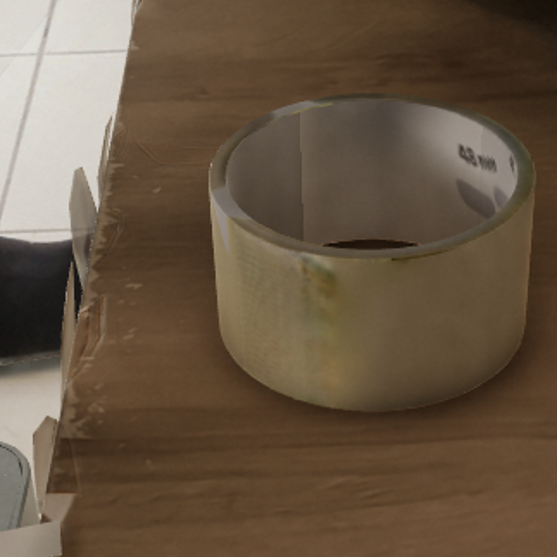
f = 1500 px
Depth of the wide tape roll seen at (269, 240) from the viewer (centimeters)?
Approximately 38.5cm
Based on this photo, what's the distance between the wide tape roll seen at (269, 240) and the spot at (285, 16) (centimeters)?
Approximately 24.7cm
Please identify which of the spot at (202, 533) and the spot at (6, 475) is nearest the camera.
The spot at (202, 533)
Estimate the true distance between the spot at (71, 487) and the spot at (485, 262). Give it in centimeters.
Approximately 12.1cm
